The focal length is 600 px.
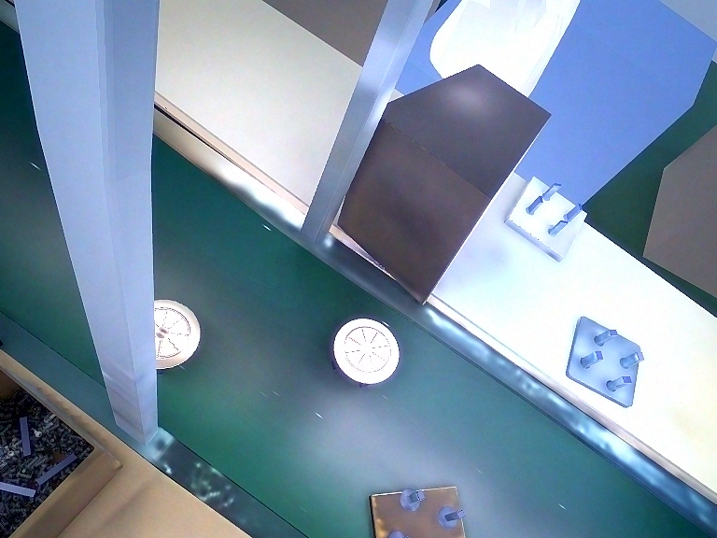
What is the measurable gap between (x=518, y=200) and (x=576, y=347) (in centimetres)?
32.5

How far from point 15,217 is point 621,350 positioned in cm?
109.5

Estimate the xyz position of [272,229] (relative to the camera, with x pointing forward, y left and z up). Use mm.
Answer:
(1081, 155, 71)

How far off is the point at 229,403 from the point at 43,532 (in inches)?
11.32

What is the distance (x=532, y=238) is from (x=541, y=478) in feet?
1.523

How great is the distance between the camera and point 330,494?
901mm

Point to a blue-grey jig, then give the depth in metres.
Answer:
[604, 369], 1.121 metres

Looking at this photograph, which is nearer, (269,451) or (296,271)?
(269,451)

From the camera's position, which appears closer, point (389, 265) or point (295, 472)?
point (295, 472)

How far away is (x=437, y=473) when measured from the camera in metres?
0.963

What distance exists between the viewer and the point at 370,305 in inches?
42.00

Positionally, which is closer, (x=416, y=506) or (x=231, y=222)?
(x=416, y=506)

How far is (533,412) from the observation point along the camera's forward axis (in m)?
1.063

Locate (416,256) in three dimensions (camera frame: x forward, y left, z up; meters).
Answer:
(1.006, -0.098, 0.021)

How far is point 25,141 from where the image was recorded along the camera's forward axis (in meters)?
1.021

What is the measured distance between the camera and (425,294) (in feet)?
3.471

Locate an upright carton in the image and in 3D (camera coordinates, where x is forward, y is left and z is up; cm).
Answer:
(434,174), at (85.8, -10.9, 13.5)

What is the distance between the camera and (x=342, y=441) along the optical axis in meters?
0.943

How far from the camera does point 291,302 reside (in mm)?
1027
